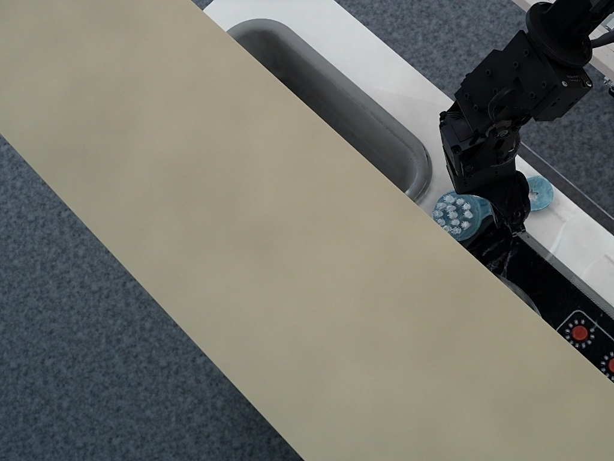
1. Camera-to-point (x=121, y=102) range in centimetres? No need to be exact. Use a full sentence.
Point (x=121, y=102) is at a depth of 57 cm.
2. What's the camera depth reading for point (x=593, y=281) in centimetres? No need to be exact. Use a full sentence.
Point (x=593, y=281) sits 94 cm from the camera.
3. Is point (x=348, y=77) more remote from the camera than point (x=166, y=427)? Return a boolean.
False
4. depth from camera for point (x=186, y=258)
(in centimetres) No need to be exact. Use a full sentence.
Seen from the camera, point (x=186, y=258) lies at a depth of 54 cm.
